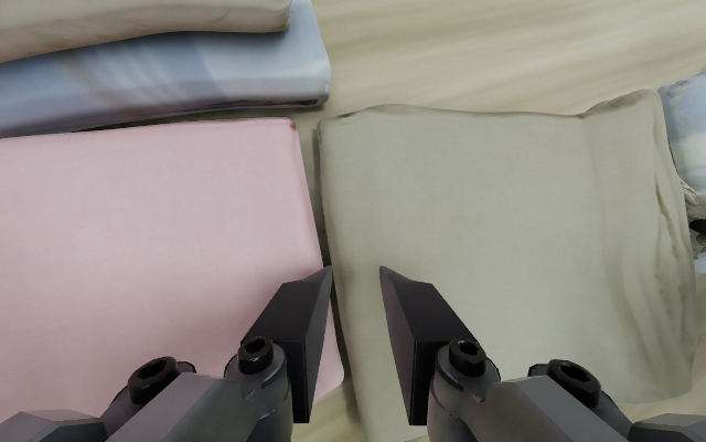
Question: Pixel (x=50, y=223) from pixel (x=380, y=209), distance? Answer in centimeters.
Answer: Just about 15.1 cm.

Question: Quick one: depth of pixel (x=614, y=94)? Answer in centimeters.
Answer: That's 20.8 cm.

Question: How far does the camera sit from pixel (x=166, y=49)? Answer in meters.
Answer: 0.094 m or so.

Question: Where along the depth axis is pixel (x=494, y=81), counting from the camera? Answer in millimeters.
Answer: Somewhere near 182 mm.

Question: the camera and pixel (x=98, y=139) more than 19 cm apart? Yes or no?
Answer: no

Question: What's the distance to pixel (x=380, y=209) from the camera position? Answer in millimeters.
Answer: Estimated at 131 mm.

